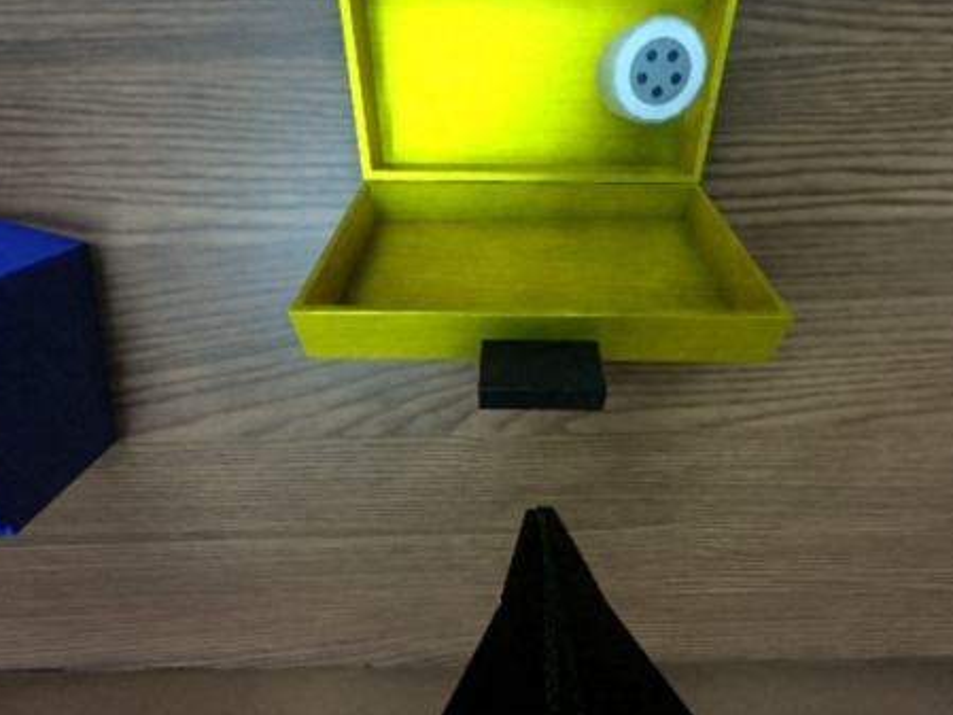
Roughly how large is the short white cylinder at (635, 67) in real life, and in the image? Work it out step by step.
Physical span ≈ 3.6 cm
Opposite edges: (596, 63), (704, 75)
Apparent span = √((704 − 596)² + (75 − 63)²) = 109 px
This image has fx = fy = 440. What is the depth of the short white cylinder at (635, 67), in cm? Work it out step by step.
Depth = focal length × physical span / apparent span = 440 × 3.6 / 109 = 14.5 cm
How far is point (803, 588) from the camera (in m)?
0.316
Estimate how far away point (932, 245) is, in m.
0.198
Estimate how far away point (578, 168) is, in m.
0.169
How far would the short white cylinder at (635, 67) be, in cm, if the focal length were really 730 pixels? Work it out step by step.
Depth = focal length × physical span / apparent span = 730 × 3.6 / 109 = 24.1 cm
